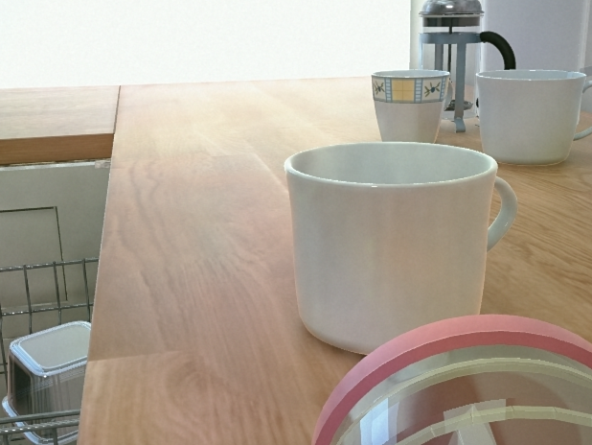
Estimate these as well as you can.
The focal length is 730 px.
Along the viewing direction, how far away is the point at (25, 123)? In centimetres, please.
101.9 centimetres
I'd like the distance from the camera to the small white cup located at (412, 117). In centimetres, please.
75.0 centimetres
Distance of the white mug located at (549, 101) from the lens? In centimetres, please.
65.6 centimetres
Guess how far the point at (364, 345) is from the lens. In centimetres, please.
31.7 centimetres
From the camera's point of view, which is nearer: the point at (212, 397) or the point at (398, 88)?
the point at (212, 397)
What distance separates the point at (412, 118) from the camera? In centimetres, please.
75.0 centimetres
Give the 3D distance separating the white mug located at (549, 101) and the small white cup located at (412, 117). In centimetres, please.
14.5 centimetres
